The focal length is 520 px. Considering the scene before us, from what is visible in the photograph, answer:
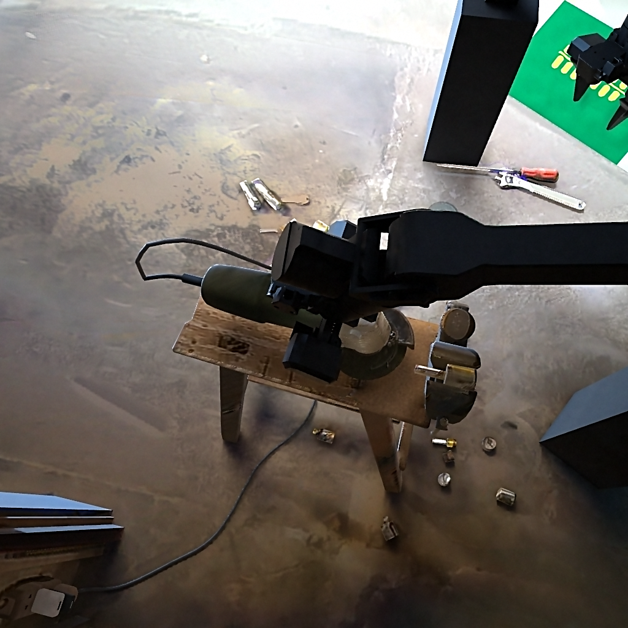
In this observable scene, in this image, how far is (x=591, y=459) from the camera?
973 millimetres

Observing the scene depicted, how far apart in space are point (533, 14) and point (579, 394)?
0.74 m

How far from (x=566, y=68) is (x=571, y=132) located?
216 millimetres

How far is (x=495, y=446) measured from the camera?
3.536 ft

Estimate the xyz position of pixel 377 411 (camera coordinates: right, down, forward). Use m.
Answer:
(0.085, 0.131, 0.701)

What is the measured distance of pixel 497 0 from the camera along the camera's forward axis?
972 mm

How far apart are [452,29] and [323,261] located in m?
0.89

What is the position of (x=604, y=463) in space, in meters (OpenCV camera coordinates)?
(0.526, 0.271, 0.947)

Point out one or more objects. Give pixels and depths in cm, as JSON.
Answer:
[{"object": "red handled screwdriver", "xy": [525, 173], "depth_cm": 131.5}, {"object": "black power cord", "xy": [271, 451], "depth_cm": 109.4}]

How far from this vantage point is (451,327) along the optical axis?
0.66 m

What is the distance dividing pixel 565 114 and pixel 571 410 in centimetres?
82.6

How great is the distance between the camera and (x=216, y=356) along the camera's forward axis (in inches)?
29.10

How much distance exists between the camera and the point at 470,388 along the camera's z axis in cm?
60.5

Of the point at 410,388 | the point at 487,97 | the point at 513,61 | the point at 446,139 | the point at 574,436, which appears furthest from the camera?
the point at 446,139

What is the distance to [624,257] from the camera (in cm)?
38.5

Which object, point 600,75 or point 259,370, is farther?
point 600,75

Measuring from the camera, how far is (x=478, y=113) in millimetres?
1182

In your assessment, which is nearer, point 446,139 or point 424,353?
point 424,353
